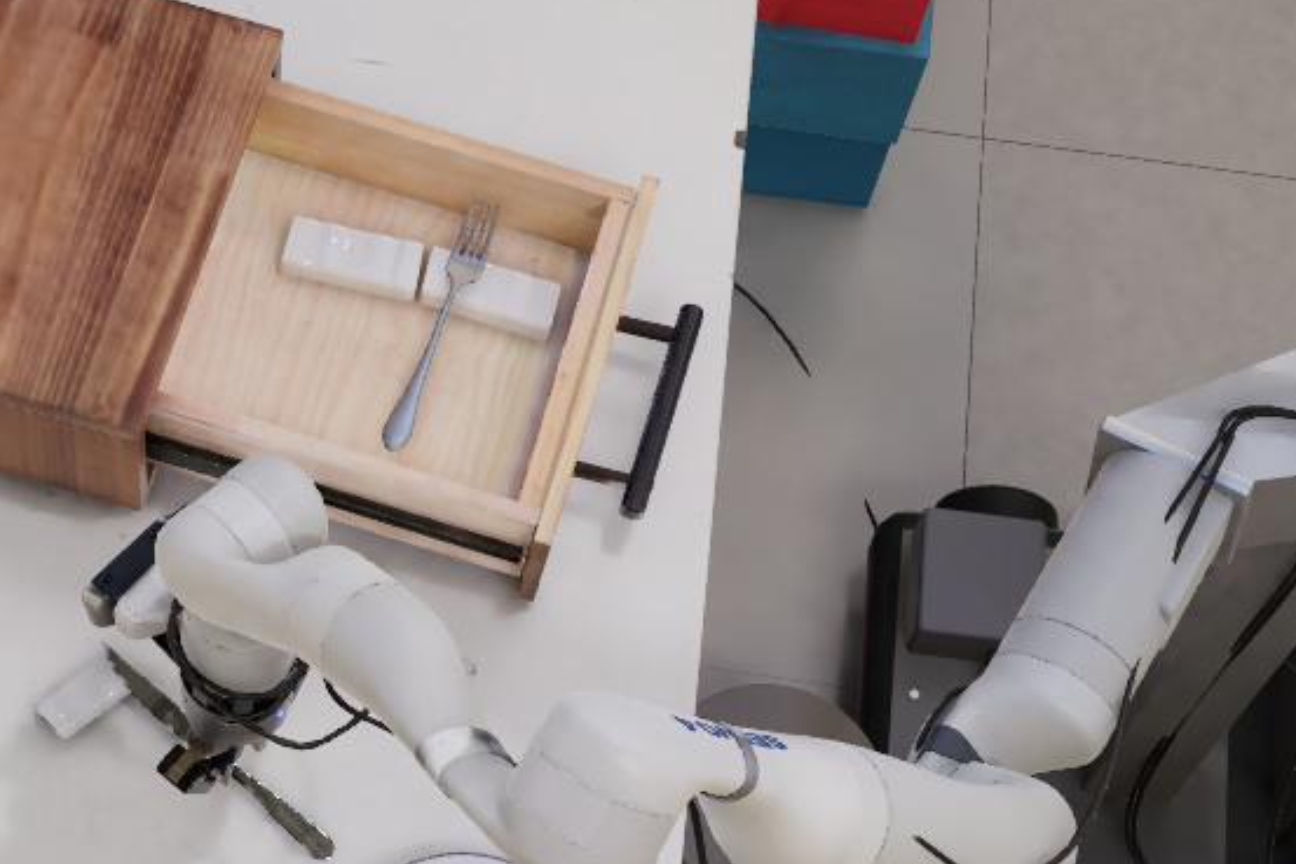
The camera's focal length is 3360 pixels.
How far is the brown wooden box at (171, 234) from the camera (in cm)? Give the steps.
True size ~ 37.3 cm
Edge pixels: (95, 498), (234, 16)
Apparent size = sqrt((234 - 95)**2 + (498 - 16)**2) = 502 px
Depth = focal length * true size / apparent size = 3360 * 37.3 / 502 = 249.7 cm
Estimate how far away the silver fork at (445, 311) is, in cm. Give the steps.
True size ~ 20.6 cm
Edge pixels: (388, 449), (491, 202)
Apparent size = sqrt((491 - 388)**2 + (449 - 202)**2) = 268 px
Depth = focal length * true size / apparent size = 3360 * 20.6 / 268 = 258.3 cm
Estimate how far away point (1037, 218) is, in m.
3.28
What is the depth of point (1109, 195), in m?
3.29
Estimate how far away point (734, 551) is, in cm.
312.3
